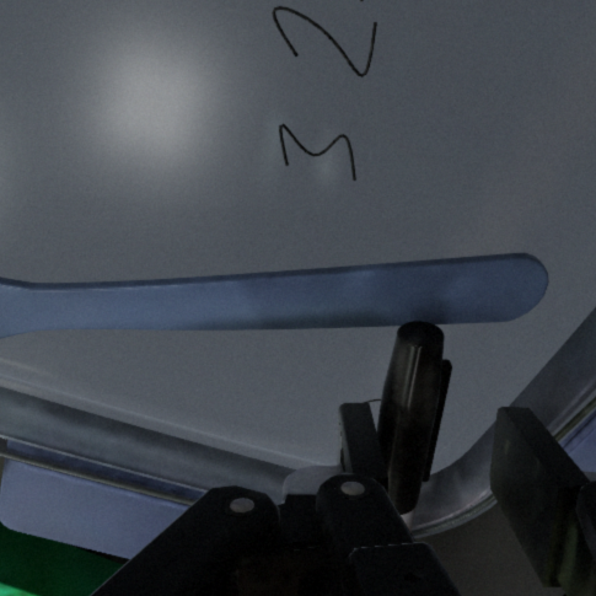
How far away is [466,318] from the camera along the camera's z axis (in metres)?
0.16

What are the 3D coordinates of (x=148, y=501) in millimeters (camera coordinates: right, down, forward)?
(-40, 54, 184)

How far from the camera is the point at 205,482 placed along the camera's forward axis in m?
0.18

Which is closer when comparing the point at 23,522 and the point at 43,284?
the point at 43,284

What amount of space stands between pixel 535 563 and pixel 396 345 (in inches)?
1.96

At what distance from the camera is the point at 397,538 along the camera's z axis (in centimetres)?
10.3

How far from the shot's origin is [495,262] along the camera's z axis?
14.9 centimetres

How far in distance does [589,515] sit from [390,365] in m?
0.05

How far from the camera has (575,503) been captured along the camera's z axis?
12.6 cm

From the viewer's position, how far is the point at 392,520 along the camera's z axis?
108mm

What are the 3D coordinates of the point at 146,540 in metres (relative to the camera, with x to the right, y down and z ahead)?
(-0.041, 0.066, 0.188)

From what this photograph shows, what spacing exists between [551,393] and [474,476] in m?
0.03

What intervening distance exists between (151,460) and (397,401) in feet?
0.22

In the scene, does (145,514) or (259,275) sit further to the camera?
(145,514)

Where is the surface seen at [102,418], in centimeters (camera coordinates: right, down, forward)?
(-5.2, 3.2, 18.4)

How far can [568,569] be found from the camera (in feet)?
0.41

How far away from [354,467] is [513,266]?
2.15 inches

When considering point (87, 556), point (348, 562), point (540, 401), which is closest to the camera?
point (348, 562)

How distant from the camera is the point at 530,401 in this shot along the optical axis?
17.4cm

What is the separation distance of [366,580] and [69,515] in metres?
0.12

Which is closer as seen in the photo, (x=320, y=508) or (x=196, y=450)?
(x=320, y=508)

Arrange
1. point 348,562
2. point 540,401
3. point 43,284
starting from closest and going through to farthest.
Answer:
point 348,562 → point 43,284 → point 540,401

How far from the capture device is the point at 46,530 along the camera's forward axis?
183 millimetres
